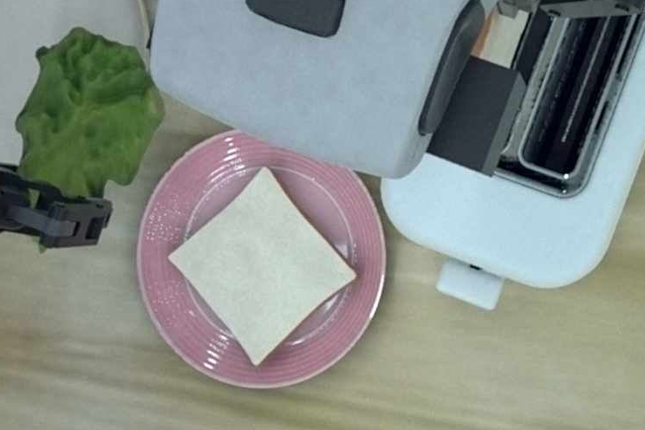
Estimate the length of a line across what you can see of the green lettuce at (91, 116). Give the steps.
Physical size ~ 9.6 cm
Opposite edges: (29, 94), (151, 138)
Size in the image = sqrt((151 - 29)**2 + (138 - 94)**2) = 130 px
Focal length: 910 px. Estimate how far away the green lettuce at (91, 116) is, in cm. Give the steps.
Depth = focal length * physical size / size in the image = 910 * 9.6 / 130 = 67.2 cm
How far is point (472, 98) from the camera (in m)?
0.21
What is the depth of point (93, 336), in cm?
71.9
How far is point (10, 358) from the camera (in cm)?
73.2
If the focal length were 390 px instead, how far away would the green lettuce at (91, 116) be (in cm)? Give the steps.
Depth = focal length * physical size / size in the image = 390 * 9.6 / 130 = 28.8 cm
